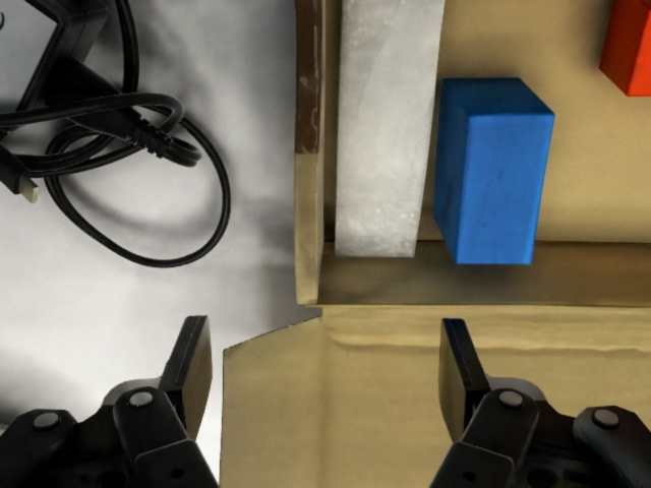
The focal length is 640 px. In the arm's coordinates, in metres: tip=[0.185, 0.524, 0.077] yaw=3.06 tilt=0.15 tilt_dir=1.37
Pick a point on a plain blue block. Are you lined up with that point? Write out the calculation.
Plain blue block: at (473, 196)
Spot straight below the gripper: (329, 194)
Offset right in the picture ≈ 0.052 m
Offset up in the picture ≈ 0.016 m
Picture right, in the arm's axes = (cos(yaw), sin(yaw)) = (cos(3.06), sin(3.06)) = (-0.997, 0.082)
Picture up, in the arm's axes = (-sin(yaw), cos(yaw)) = (-0.082, -0.997)
Move = offset right × picture right + offset up × picture up = 0.052 × (-0.997, 0.082) + 0.016 × (-0.082, -0.997) = (-0.053, -0.012) m
New position = tip + move = (0.185, 0.524) + (-0.053, -0.012) = (0.132, 0.512) m
Length of the move = √((-0.053)² + (-0.012)²) = 0.054 m
Lined up (within 0.02 m)? 0.054 ≥ 0.02, so no
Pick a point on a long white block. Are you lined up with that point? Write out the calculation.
Long white block: at (386, 196)
Spot straight below the gripper: (329, 194)
Offset right in the picture ≈ 0.023 m
Offset up in the picture ≈ 0.006 m
Picture right, in the arm's axes = (cos(yaw), sin(yaw)) = (cos(3.06), sin(3.06)) = (-0.997, 0.082)
Picture up, in the arm's axes = (-sin(yaw), cos(yaw)) = (-0.082, -0.997)
Move = offset right × picture right + offset up × picture up = 0.023 × (-0.997, 0.082) + 0.006 × (-0.082, -0.997) = (-0.023, -0.004) m
New position = tip + move = (0.185, 0.524) + (-0.023, -0.004) = (0.162, 0.520) m
Length of the move = √((-0.023)² + (-0.004)²) = 0.023 m
Lined up (within 0.02 m)? 0.023 ≥ 0.02, so no
